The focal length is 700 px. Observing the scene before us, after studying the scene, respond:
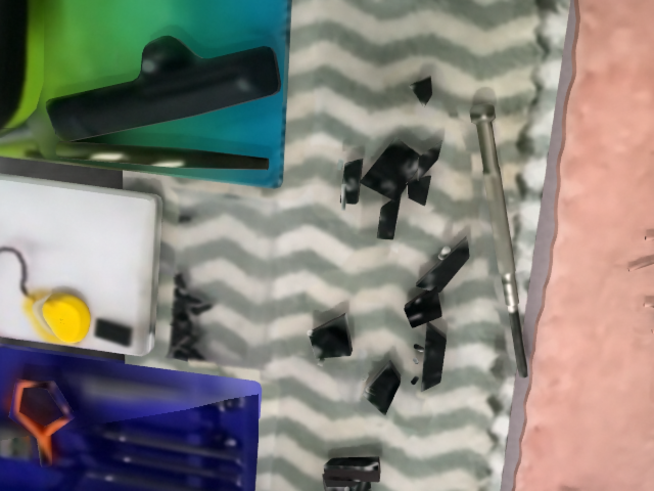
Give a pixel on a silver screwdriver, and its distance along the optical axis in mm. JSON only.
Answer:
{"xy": [487, 140], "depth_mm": 240}

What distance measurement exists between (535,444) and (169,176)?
17.1 centimetres

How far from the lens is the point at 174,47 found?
0.823 feet

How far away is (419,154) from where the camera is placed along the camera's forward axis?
0.246 metres

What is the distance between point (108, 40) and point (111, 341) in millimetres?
115

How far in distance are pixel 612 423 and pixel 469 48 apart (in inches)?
5.69

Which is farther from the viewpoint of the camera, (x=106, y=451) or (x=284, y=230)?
(x=106, y=451)

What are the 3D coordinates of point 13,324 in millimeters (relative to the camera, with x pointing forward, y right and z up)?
(287, -127, -32)

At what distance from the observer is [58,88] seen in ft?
0.882

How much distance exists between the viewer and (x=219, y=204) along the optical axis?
267 millimetres

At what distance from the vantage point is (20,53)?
25.3 cm

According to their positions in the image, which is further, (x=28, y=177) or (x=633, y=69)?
(x=28, y=177)

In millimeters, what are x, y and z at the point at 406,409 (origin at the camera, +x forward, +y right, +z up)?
(268, 30, -62)

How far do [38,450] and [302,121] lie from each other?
0.178m

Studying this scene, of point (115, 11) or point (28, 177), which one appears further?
point (28, 177)

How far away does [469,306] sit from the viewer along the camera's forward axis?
0.844 feet

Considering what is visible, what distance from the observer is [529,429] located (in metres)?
0.263

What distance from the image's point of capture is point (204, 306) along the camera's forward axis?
27.4 cm
